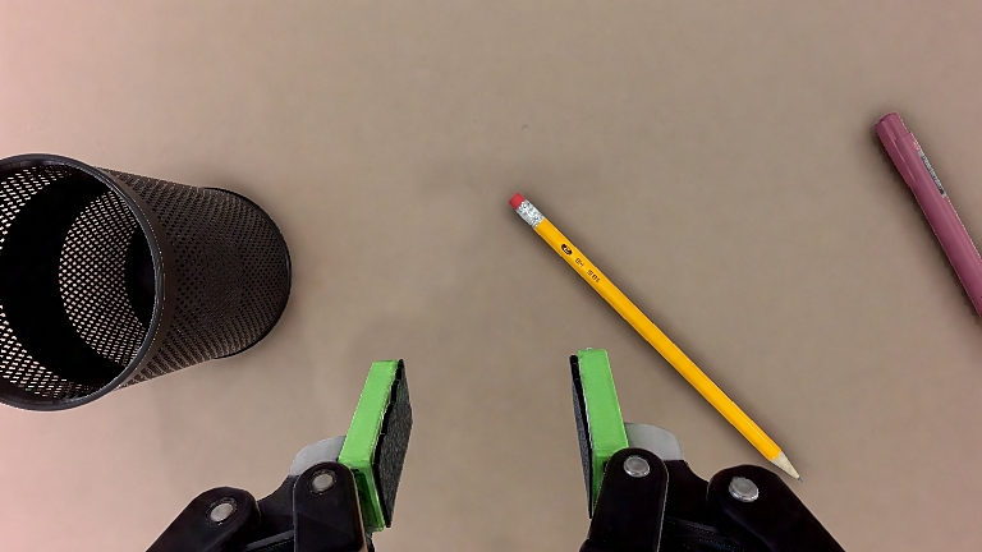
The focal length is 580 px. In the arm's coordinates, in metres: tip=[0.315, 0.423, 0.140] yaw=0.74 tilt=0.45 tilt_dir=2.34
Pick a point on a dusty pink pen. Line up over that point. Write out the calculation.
Dusty pink pen: pixel (972, 283)
Going straight down, the gripper lands at: (507, 328)
Offset right in the image ~ 0.201 m
Offset up in the image ~ 0.010 m
Image right, in the arm's axes = (cos(yaw), sin(yaw)) = (cos(0.74), sin(0.74)) = (0.738, 0.674)
Image up, in the arm's axes = (-sin(yaw), cos(yaw)) = (-0.674, 0.738)
Move = offset right * image right + offset up * image up = 0.201 * (0.738, 0.674) + 0.010 * (-0.674, 0.738) = (0.142, 0.143) m
Goal = tip + move = (0.315, 0.423) + (0.142, 0.143) = (0.457, 0.566) m
Length of the move = sqrt(0.142**2 + 0.143**2) = 0.202 m
Lined up before the move (within 0.02 m)? 0.202 >= 0.02, so no
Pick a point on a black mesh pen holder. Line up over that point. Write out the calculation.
Black mesh pen holder: pixel (205, 285)
Going straight down, the gripper lands at: (507, 328)
Offset right in the image ~ -0.103 m
Offset up in the image ~ 0.031 m
Image right, in the arm's axes = (cos(yaw), sin(yaw)) = (cos(0.74), sin(0.74)) = (0.738, 0.674)
Image up, in the arm's axes = (-sin(yaw), cos(yaw)) = (-0.674, 0.738)
Move = offset right * image right + offset up * image up = -0.103 * (0.738, 0.674) + 0.031 * (-0.674, 0.738) = (-0.097, -0.047) m
Goal = tip + move = (0.315, 0.423) + (-0.097, -0.047) = (0.218, 0.376) m
Length of the move = sqrt((-0.097)**2 + (-0.047)**2) = 0.108 m
Lined up before the move (within 0.02 m)? 0.108 >= 0.02, so no
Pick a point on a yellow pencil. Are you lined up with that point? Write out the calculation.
Yellow pencil: pixel (761, 441)
Going straight down, the gripper lands at: (507, 328)
Offset right in the image ~ 0.111 m
Offset up in the image ~ -0.055 m
Image right, in the arm's axes = (cos(yaw), sin(yaw)) = (cos(0.74), sin(0.74)) = (0.738, 0.674)
Image up, in the arm's axes = (-sin(yaw), cos(yaw)) = (-0.674, 0.738)
Move = offset right * image right + offset up * image up = 0.111 * (0.738, 0.674) + (-0.055) * (-0.674, 0.738) = (0.119, 0.034) m
Goal = tip + move = (0.315, 0.423) + (0.119, 0.034) = (0.434, 0.457) m
Length of the move = sqrt(0.119**2 + 0.034**2) = 0.124 m
Lined up (within 0.02 m)? 0.124 >= 0.02, so no
